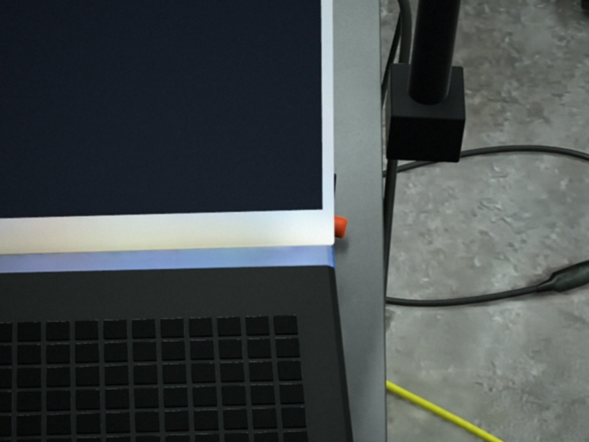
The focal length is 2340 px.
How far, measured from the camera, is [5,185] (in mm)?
1583

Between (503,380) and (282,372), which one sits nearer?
(282,372)

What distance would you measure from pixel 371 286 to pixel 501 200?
44.48 inches

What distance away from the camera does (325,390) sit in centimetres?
153.1

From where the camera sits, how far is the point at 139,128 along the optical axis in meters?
1.59

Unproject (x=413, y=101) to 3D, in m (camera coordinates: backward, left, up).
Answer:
(-1.871, -0.095, 0.096)

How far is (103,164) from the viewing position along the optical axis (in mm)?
1587

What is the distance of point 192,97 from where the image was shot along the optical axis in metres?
1.58

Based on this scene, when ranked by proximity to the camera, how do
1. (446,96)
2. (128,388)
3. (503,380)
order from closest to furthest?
1. (128,388)
2. (446,96)
3. (503,380)

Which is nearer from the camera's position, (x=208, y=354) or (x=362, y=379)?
(x=208, y=354)

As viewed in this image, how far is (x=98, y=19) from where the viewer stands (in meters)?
1.57

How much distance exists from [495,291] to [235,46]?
4.058 ft

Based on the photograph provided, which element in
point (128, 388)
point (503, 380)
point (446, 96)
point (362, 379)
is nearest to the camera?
point (128, 388)

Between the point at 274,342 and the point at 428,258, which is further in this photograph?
the point at 428,258

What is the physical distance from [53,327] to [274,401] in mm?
157

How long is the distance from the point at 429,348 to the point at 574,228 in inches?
10.47

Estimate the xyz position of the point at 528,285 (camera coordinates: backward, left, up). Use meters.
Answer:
(-2.779, -0.279, -0.077)

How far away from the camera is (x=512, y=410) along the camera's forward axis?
265.8 cm

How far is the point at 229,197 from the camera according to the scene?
1599mm

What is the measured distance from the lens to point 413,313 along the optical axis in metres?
2.74

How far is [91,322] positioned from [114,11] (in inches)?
8.25

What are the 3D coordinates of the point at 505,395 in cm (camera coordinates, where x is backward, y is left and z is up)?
(-267.1, -24.1, -20.0)

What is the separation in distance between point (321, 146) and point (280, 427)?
0.676 feet
